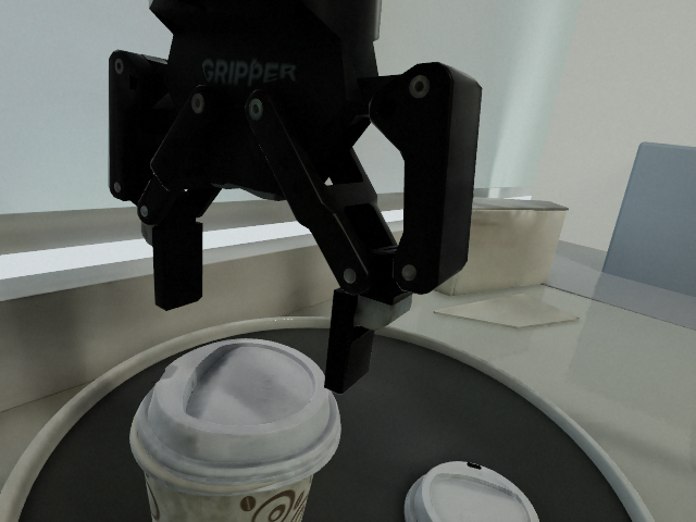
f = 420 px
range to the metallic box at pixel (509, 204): 83.2 centimeters
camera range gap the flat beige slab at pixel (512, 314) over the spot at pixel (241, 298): 18.0 centimeters
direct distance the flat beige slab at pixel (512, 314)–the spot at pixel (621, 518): 43.3 centimeters
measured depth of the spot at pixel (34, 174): 41.2 centimeters
